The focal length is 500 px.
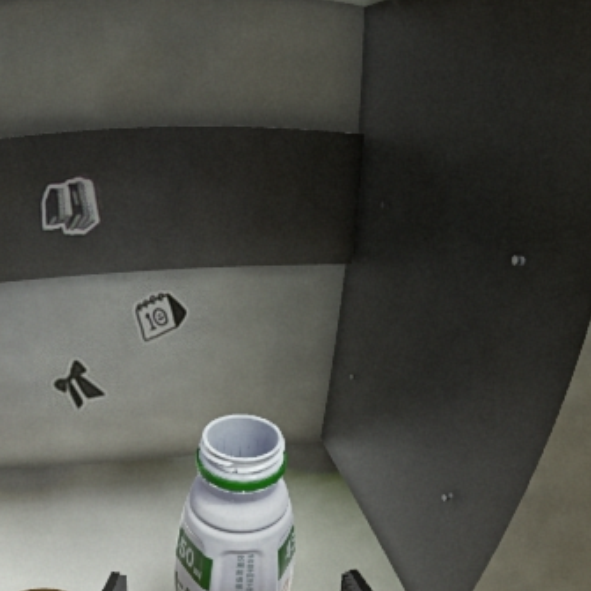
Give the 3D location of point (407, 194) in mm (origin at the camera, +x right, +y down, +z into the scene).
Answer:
(79, -72, 345)

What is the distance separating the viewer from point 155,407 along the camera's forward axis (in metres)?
0.440

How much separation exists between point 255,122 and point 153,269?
5.57 inches

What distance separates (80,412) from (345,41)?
397 mm

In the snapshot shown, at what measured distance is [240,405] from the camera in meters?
0.469

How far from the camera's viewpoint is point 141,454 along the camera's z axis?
45.4 centimetres

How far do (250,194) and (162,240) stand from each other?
0.077m

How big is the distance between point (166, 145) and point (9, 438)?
303mm

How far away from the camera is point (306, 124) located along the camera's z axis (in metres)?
0.392

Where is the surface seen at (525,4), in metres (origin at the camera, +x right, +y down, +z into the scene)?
(0.121, -0.151, 0.213)

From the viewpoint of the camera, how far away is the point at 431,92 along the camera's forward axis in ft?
0.996

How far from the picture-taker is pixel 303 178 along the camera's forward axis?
39.6cm

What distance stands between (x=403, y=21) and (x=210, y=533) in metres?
0.343

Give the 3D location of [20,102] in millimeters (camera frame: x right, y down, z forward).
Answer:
(-193, -150, 313)

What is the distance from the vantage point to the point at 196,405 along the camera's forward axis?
454 millimetres

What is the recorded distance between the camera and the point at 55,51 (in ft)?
1.013

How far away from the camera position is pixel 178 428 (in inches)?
17.98

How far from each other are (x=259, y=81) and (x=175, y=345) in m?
0.232
